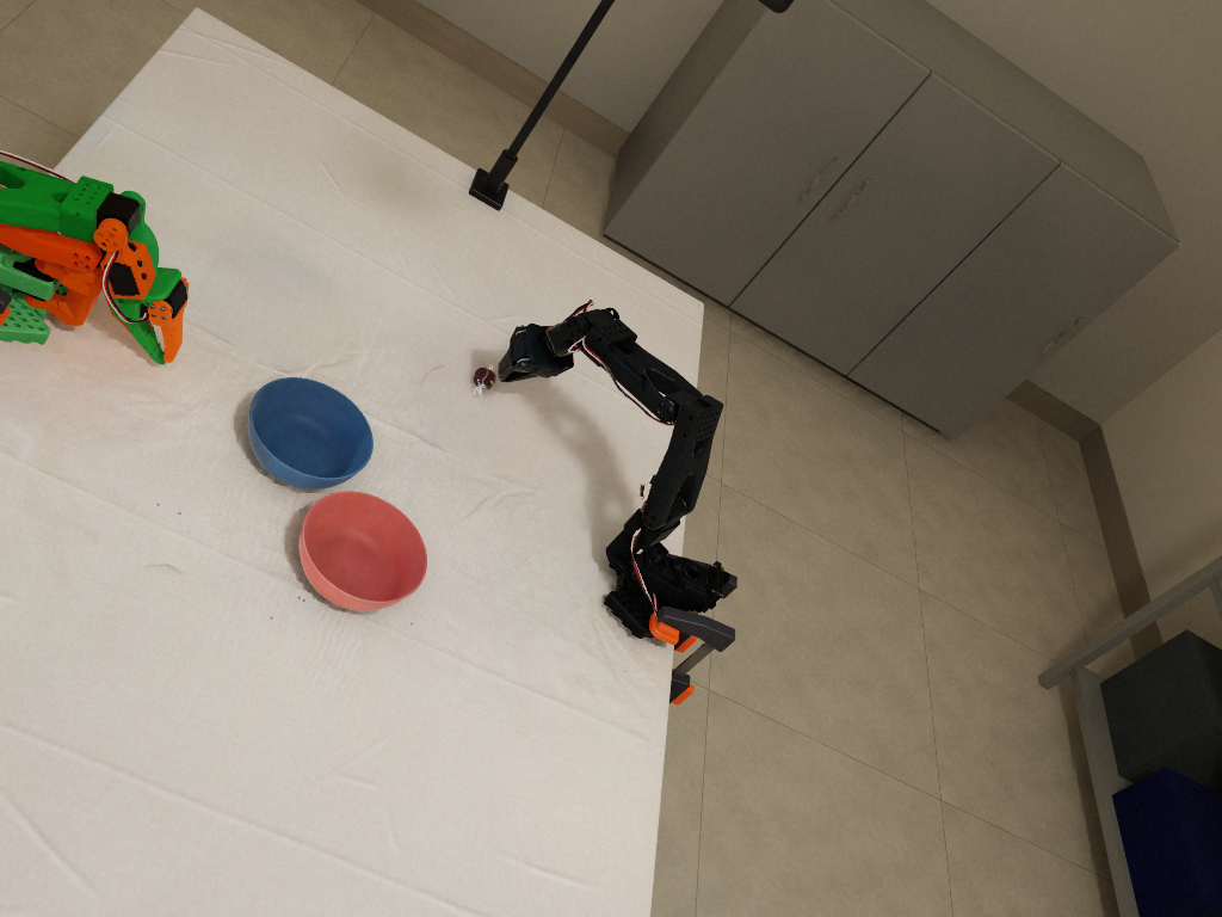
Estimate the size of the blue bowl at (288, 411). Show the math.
True span ≈ 13.0 cm
Opposite edges: (248, 433), (372, 433)
Span in the image = 372 - 248 = 124 px
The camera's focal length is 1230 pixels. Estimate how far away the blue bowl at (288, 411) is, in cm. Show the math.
Distance from the camera = focal length × true span / span in the image = 1230 × 13.0 / 124 = 129.0 cm
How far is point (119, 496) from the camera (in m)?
1.104
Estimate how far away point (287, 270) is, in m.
1.402
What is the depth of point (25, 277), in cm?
112.3
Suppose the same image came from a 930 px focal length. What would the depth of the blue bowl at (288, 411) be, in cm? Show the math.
Distance from the camera = focal length × true span / span in the image = 930 × 13.0 / 124 = 97.5 cm
